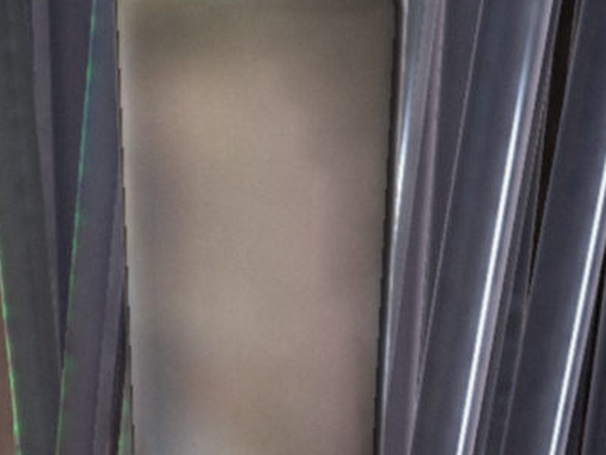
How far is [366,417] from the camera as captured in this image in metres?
0.12

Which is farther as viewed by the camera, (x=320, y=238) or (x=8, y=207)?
(x=8, y=207)

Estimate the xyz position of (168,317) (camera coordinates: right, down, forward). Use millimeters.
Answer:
(-14, 9, 114)

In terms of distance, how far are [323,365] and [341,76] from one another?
0.098ft

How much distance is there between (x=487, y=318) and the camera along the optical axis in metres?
0.19

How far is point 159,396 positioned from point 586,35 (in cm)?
9.5

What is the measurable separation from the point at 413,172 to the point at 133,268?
3.06 inches

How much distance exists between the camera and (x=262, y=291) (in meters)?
0.11

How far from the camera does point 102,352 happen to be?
236mm

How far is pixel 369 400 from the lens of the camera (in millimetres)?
115

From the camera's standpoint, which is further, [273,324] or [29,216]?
[29,216]

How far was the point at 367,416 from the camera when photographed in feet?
0.38

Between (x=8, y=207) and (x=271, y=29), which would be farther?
(x=8, y=207)

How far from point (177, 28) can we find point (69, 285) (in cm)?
14.8

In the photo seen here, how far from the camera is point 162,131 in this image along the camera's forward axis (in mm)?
106

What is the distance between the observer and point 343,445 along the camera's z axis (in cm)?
11.7

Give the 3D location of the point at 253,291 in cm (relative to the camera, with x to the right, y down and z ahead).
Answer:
(-0.5, 0.6, 11.2)
